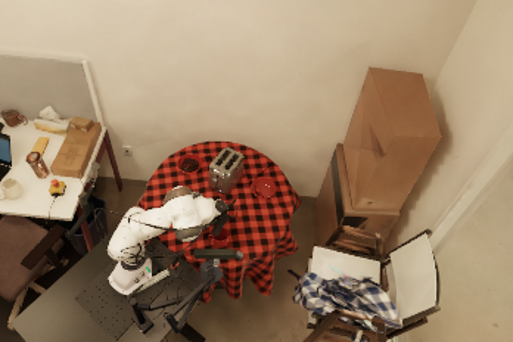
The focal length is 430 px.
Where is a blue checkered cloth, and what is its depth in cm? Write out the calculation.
Position in the image: (323, 298)
Edge pixels: (297, 283), (394, 304)
Size in pixels = sqrt((394 - 297)^2 + (304 - 283)^2) = 99 px
Real size: about 53.2 cm
Depth = focal length * real size / size in pixels = 430 * 53.2 / 99 = 231.1 cm
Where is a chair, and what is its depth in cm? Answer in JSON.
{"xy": [410, 279], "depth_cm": 227.8}
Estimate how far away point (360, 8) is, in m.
2.148
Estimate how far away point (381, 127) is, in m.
2.190
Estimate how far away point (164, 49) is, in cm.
248.6
